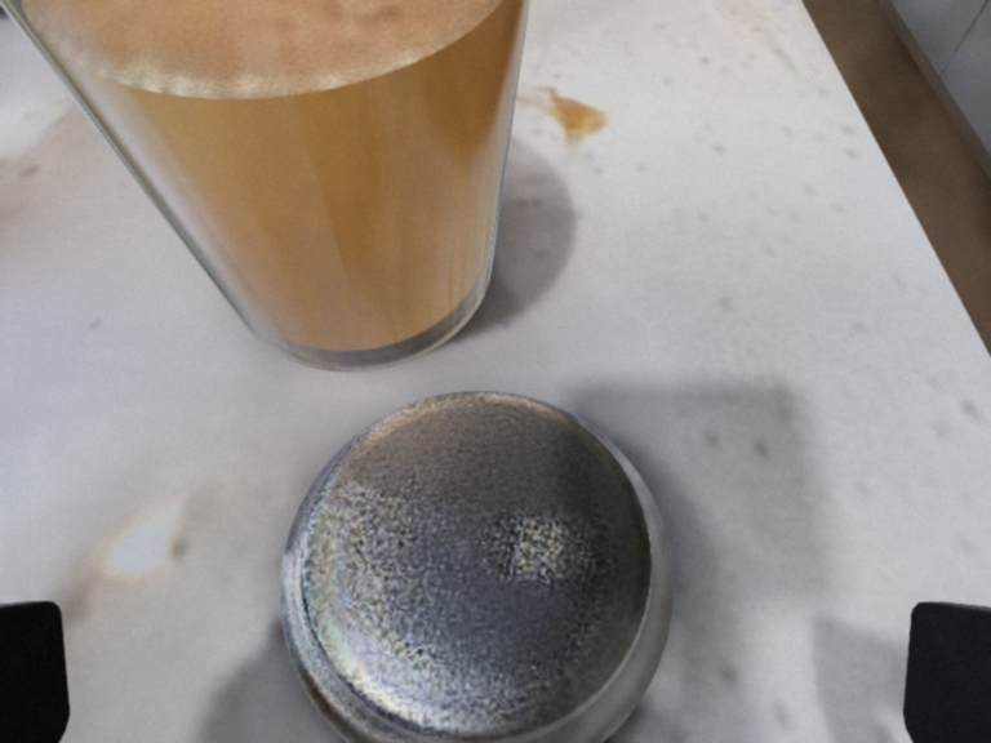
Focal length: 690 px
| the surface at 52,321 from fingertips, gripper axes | 9.8 cm to the left, then 3.1 cm up, then 8.5 cm forward |
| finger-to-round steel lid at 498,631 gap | 3.5 cm |
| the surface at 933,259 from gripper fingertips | 15.0 cm |
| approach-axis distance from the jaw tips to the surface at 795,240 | 10.0 cm |
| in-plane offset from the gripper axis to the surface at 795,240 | 7.4 cm to the right, then 5.0 cm up |
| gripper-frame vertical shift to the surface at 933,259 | 4.5 cm up |
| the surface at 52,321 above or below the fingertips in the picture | above |
